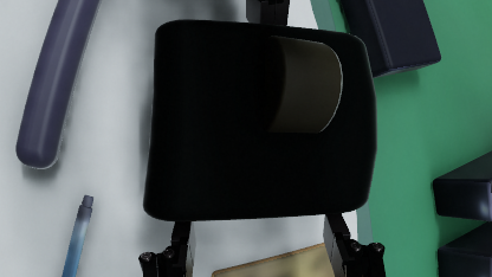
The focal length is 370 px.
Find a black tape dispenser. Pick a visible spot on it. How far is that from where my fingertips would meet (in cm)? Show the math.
Where the fingertips would meet: at (259, 227), depth ≈ 18.3 cm
Black tape dispenser: at (209, 147), depth ≈ 15.4 cm
Ahead = object depth - fingertip depth = 15.4 - 18.3 = -2.9 cm
Right of the fingertips ≈ -2.2 cm
Down from the fingertips ≈ -4.0 cm
Total distance = sqrt(ahead^2 + right^2 + down^2) = sqrt((-2.9)^2 + (-2.2)^2 + (-4.0)^2) = 5.4 cm
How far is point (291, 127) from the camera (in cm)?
16.0
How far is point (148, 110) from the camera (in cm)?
21.2
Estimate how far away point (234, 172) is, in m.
0.157
